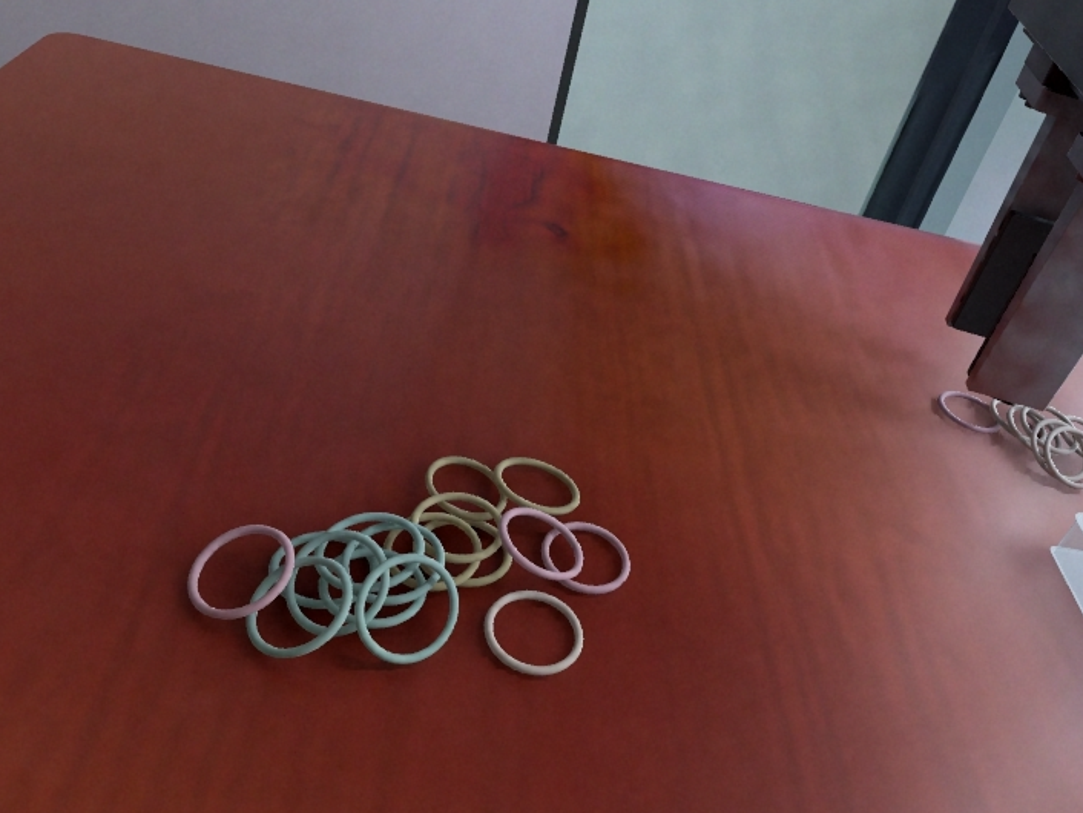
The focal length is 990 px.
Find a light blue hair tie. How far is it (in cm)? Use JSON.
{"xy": [451, 585], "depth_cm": 18.9}
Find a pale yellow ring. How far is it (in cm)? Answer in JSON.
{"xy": [523, 460], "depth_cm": 23.4}
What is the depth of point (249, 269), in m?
0.272
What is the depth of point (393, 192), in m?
0.330
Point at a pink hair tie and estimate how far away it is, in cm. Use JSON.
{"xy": [500, 525], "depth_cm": 20.5}
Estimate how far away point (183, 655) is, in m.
0.173
